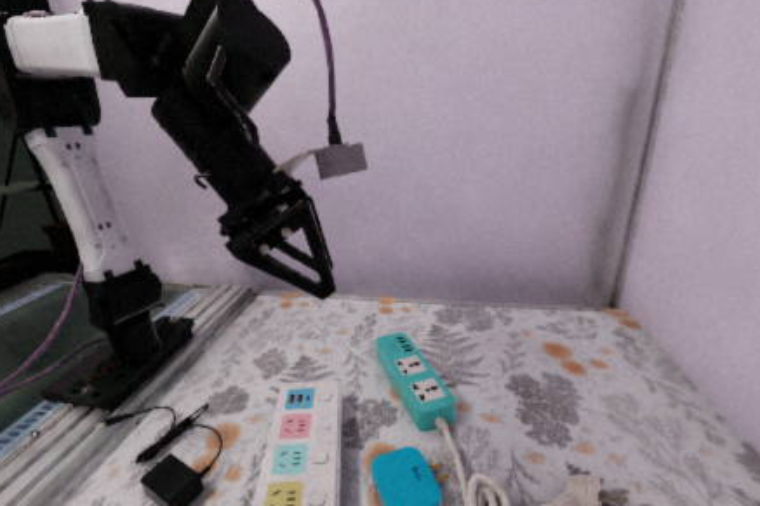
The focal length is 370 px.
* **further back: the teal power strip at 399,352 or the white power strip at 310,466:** The teal power strip.
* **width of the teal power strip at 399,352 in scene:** 0.06 metres.
